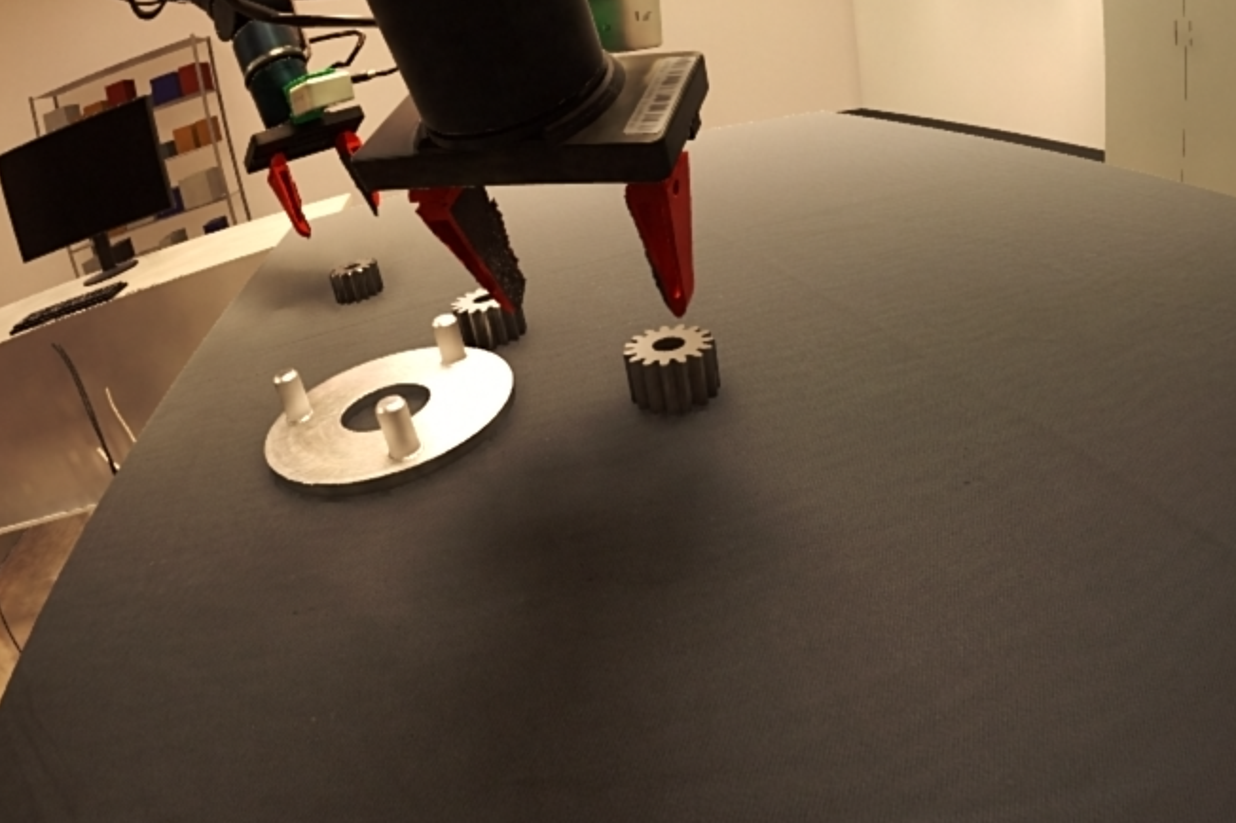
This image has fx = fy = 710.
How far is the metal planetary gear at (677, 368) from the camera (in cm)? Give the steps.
Physical size ≈ 4.1 cm
Opposite edges: (627, 375), (718, 364)
Apparent size = √((718 - 627)² + (375 - 364)²) = 92 px
Distance = focal length · physical size / apparent size = 710 · 4.1 / 92 = 31.6 cm
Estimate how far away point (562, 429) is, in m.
0.315
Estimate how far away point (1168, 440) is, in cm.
23.4
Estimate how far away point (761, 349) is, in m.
0.363
